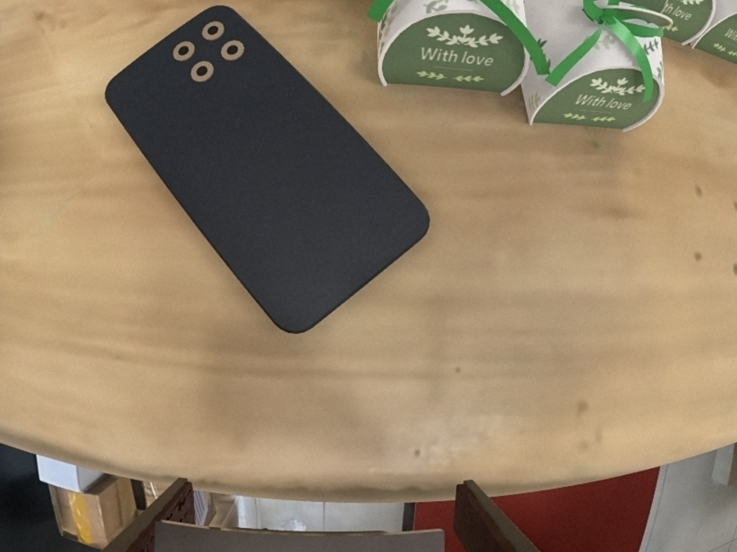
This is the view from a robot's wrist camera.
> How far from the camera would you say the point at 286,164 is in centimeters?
19.1
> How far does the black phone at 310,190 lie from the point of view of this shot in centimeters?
19.1
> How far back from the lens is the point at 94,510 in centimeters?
49.7
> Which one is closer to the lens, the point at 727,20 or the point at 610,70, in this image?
point at 610,70
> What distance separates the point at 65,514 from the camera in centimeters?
49.3
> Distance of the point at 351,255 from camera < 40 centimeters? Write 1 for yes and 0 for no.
1
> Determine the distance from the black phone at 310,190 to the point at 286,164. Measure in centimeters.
1.7
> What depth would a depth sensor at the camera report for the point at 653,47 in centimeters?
14.8
